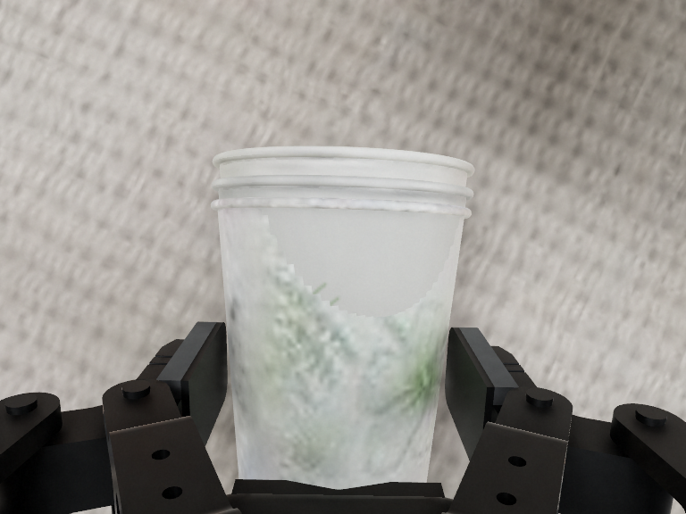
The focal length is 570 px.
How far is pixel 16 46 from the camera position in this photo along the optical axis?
7.78 inches

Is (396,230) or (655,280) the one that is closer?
(396,230)

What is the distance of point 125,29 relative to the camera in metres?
0.198

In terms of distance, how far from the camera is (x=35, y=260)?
19.3 cm

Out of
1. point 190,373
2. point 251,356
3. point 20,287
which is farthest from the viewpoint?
point 20,287

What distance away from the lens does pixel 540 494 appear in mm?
73

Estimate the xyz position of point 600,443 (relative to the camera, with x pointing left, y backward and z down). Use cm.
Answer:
(-4.7, -10.3, 3.4)

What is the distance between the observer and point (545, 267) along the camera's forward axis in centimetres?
19.6

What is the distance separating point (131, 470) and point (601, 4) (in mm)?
210

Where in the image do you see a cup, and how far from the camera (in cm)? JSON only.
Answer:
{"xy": [372, 272], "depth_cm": 12.8}

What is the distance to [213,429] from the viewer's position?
190 mm

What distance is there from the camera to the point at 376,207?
0.407 feet

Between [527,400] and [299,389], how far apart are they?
0.052 meters

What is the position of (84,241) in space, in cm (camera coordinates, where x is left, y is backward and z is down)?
(8.9, -19.4, -0.5)

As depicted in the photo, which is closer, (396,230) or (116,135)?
(396,230)

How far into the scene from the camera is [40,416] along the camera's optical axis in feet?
0.319

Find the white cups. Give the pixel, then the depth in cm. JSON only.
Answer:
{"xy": [347, 379], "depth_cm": 13.0}

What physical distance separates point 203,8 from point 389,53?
0.068m

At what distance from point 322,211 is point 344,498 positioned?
63 millimetres
